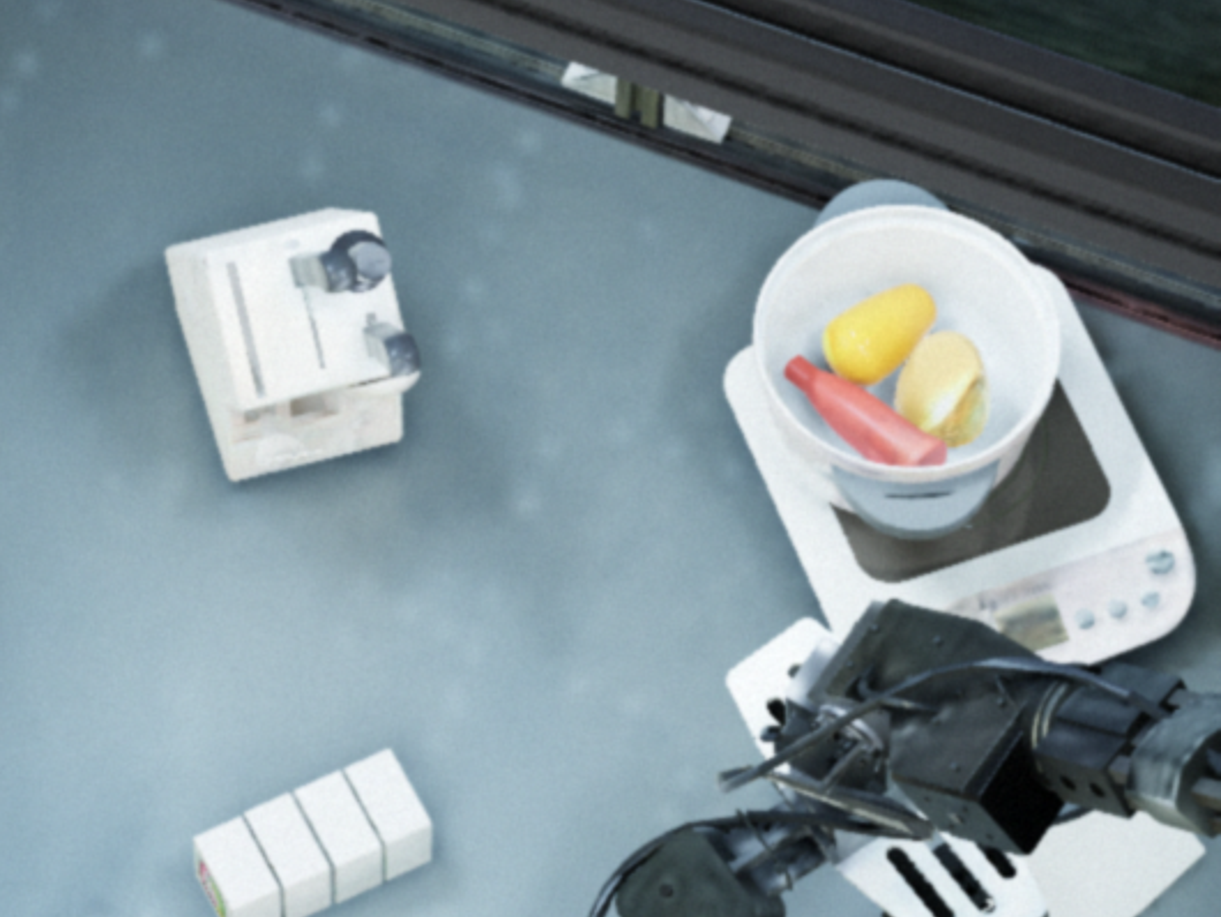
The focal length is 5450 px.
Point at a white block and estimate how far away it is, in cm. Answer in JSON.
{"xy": [229, 867], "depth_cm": 216.6}
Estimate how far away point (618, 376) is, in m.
2.320
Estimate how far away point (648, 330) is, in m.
2.331
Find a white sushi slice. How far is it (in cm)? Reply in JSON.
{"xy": [321, 805], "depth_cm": 217.9}
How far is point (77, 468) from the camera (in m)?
2.295
